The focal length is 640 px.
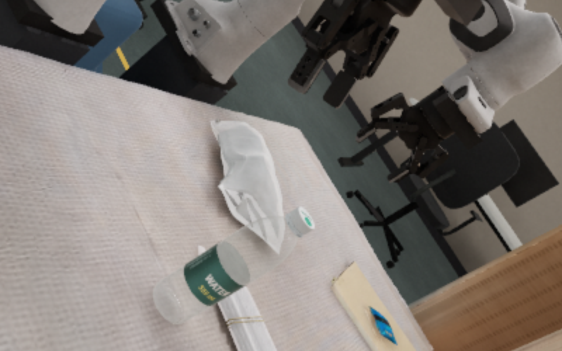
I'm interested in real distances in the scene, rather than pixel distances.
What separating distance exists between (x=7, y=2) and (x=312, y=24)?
0.534m

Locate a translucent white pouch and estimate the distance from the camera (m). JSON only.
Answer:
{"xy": [252, 187], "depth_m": 1.098}

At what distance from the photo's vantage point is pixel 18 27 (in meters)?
0.922

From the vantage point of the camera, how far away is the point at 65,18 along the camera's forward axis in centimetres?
95.0

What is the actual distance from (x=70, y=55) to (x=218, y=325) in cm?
50.0

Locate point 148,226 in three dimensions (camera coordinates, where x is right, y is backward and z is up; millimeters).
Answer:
(-184, -875, -71)

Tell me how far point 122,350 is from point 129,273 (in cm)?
11.8

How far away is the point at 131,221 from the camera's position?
84.7cm

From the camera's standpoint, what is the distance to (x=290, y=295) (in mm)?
1137

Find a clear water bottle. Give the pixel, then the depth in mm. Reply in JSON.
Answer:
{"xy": [266, 239], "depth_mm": 724}

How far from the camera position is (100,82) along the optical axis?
1005 millimetres

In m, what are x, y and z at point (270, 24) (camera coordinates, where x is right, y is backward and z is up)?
(-0.025, -1.366, 0.314)

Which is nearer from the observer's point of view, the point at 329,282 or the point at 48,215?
the point at 48,215

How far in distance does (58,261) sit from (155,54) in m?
0.829

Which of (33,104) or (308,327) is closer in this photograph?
(33,104)

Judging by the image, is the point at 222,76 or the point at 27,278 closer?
the point at 27,278

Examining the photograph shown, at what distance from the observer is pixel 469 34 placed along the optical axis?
104.6cm

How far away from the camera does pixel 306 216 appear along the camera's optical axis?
736 millimetres

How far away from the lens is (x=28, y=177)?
719mm
